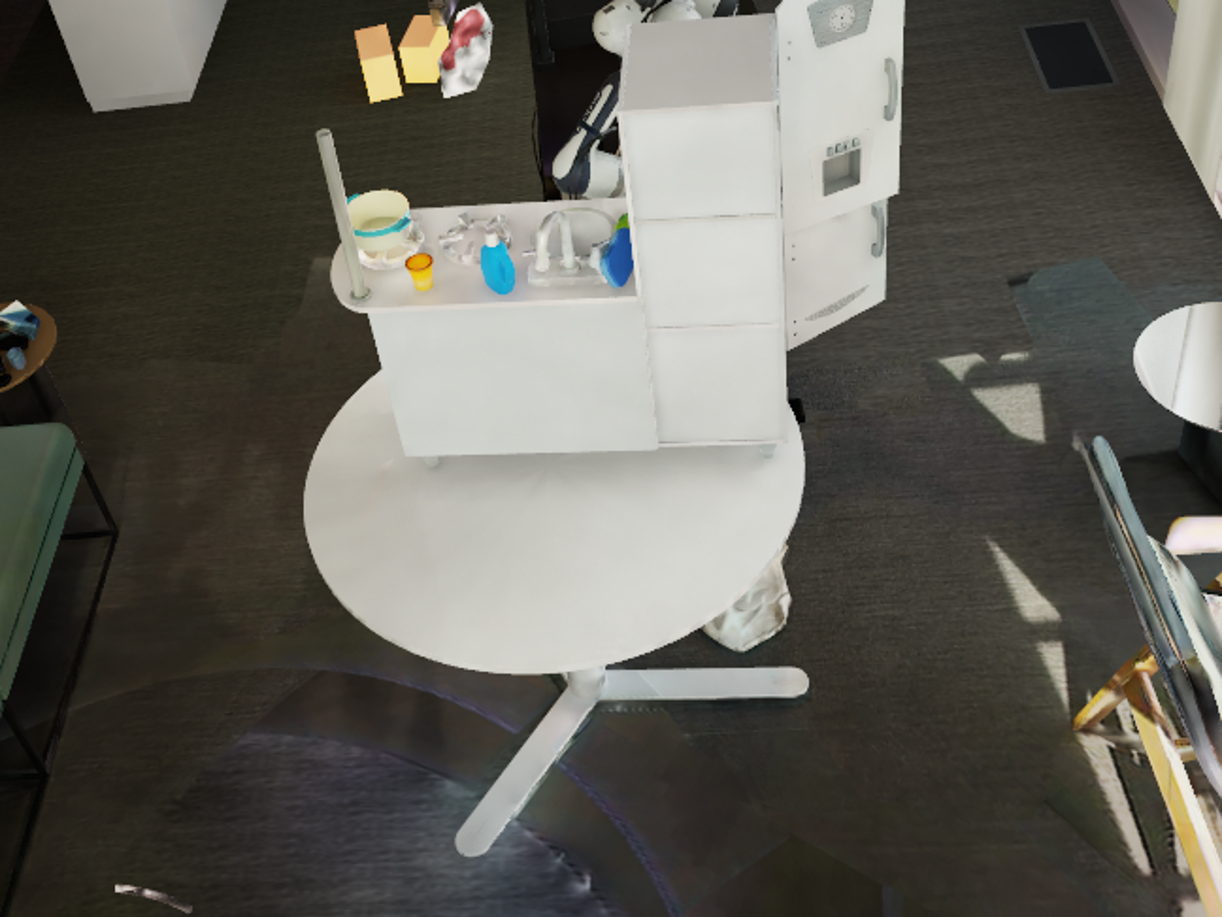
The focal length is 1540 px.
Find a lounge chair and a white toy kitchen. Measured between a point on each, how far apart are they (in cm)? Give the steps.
Lounge chair: at (1187, 610), depth ~ 274.4 cm
White toy kitchen: at (732, 123), depth ~ 247.1 cm
Gap across the image ~ 118.7 cm
Depth gap = 274.4 - 247.1 = 27.3 cm
Straight-line distance = sqrt(gap across the image**2 + depth gap**2) = sqrt(118.7**2 + 27.3**2) = 121.8 cm
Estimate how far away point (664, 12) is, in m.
2.950
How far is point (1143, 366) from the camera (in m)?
3.545
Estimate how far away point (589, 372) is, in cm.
284.9
